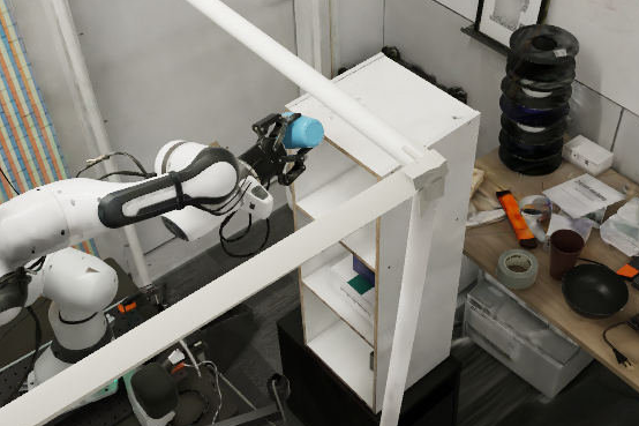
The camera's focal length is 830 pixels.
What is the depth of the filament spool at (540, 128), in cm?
246.4
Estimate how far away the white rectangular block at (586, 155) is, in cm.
254.2
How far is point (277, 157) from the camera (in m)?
1.63
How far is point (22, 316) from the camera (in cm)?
209.4
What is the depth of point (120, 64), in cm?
281.1
